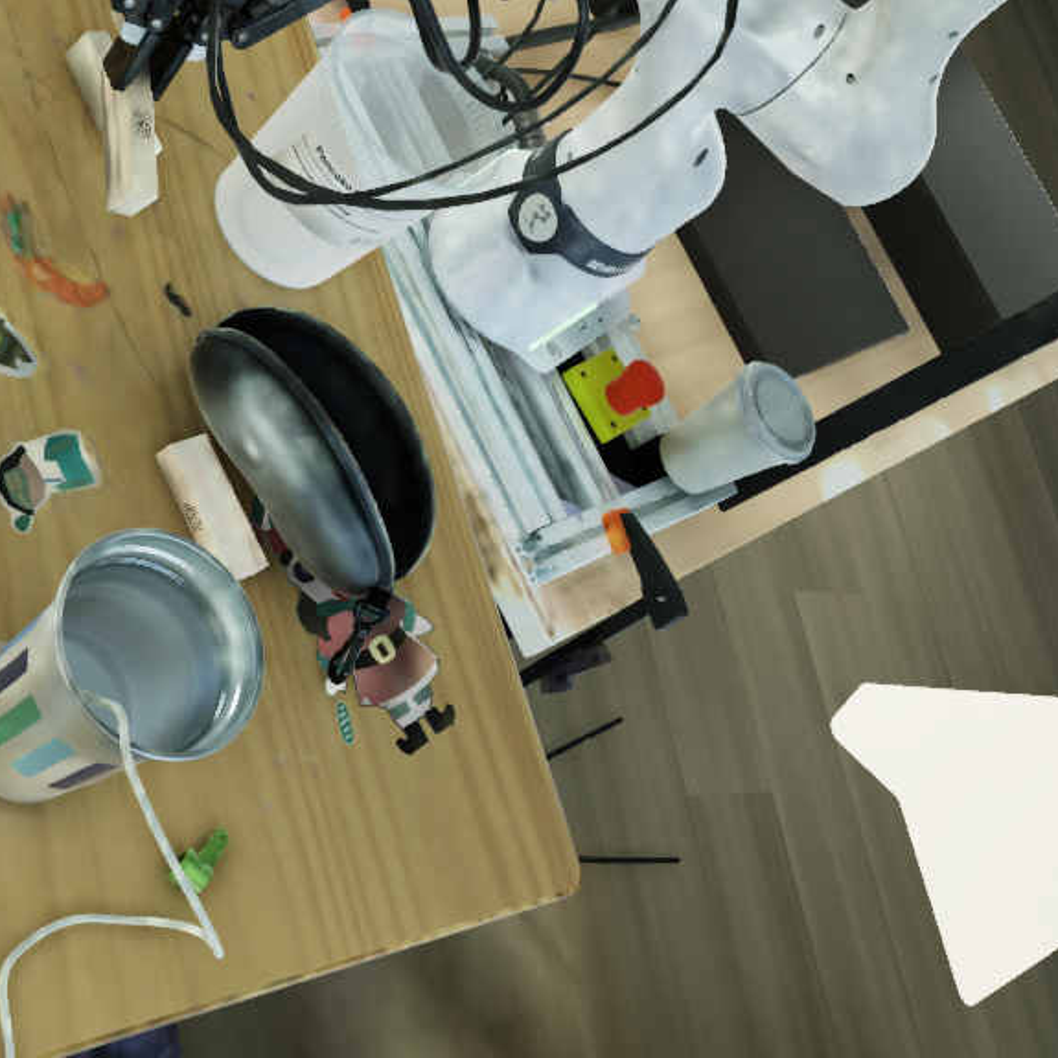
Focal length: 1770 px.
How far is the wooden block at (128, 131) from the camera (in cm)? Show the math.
Actual size: about 6.1 cm
Endpoints: (127, 86), (132, 215)
Size in pixels = sqrt((132 - 127)^2 + (215 - 86)^2) = 129 px
Depth = focal length * actual size / size in pixels = 1770 * 6.1 / 129 = 83.7 cm
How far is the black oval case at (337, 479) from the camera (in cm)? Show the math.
Actual size: about 16.7 cm
Endpoints: (255, 307), (391, 593)
Size in pixels = sqrt((391 - 255)^2 + (593 - 307)^2) = 317 px
Depth = focal length * actual size / size in pixels = 1770 * 16.7 / 317 = 93.2 cm
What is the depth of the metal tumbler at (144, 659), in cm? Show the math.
Actual size: about 13.5 cm
Endpoints: (22, 802), (225, 566)
Size in pixels = sqrt((225 - 22)^2 + (802 - 566)^2) = 311 px
Depth = focal length * actual size / size in pixels = 1770 * 13.5 / 311 = 76.8 cm
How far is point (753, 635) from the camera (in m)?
2.688
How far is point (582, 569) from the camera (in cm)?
146.5
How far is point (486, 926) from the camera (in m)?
2.107
